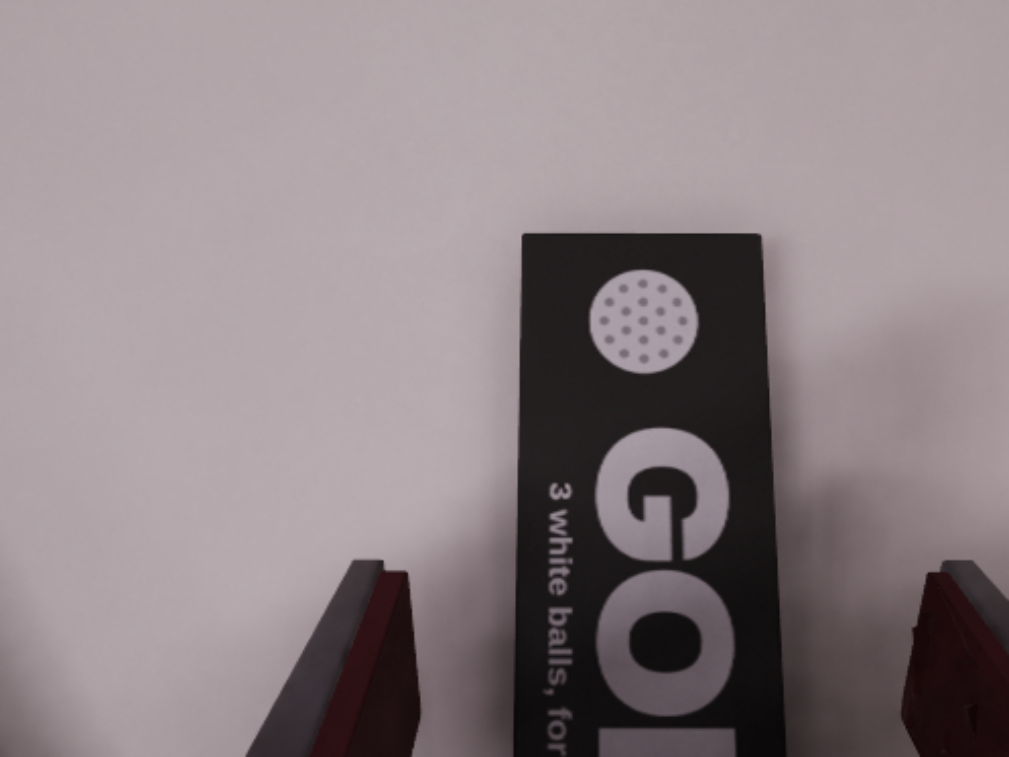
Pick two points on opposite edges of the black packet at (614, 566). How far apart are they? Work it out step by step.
Physical span ≈ 4.1 cm
Endpoints: (515, 566), (777, 566)
Apparent span = 777 - 515 = 262 px
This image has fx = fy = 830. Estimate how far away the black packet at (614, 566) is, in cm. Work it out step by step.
Depth = focal length × physical span / apparent span = 830 × 4.1 / 262 = 13.0 cm
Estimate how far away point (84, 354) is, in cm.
17.3
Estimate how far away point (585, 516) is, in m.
0.131
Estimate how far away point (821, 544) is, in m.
0.167
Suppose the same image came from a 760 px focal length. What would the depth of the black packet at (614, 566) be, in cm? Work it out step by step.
Depth = focal length × physical span / apparent span = 760 × 4.1 / 262 = 11.9 cm
